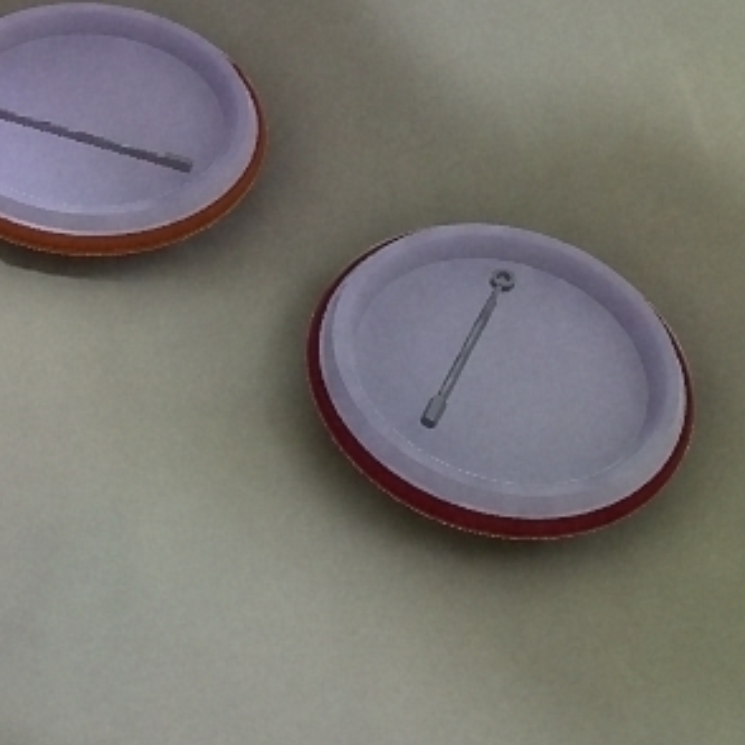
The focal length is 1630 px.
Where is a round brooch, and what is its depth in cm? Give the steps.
Pixel: (503, 368)
Endpoints: (324, 293), (676, 469)
Size in the image = √((676 - 324)² + (469 - 293)²) = 394 px
Actual size ≈ 5.0 cm
Distance = focal length · actual size / size in the image = 1630 · 5.0 / 394 = 20.7 cm
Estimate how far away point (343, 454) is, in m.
0.20
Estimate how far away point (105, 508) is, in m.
0.19
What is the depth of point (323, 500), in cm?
19.8
